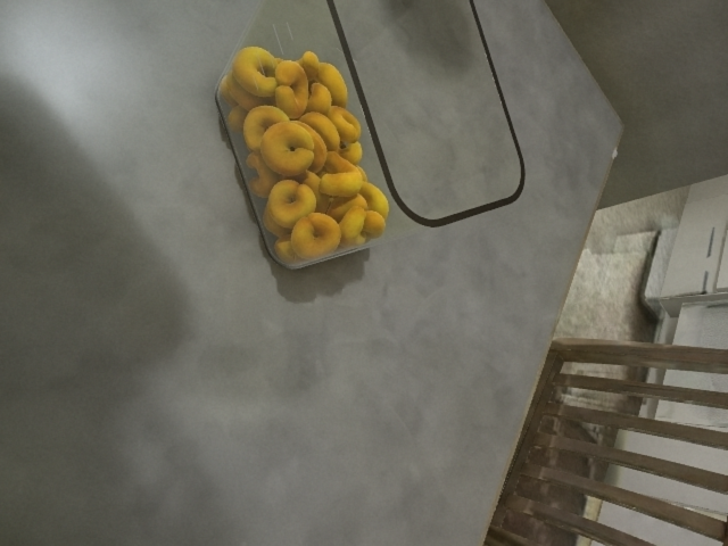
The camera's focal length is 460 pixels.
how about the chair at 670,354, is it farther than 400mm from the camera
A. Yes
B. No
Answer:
A
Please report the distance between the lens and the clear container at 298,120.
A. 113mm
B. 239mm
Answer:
B
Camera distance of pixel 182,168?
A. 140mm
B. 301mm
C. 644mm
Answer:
B
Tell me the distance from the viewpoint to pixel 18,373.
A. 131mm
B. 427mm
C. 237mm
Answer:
C
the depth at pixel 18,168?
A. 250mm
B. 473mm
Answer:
A
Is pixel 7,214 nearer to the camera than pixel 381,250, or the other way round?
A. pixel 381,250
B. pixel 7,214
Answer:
B
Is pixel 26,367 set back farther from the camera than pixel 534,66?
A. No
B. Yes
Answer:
A
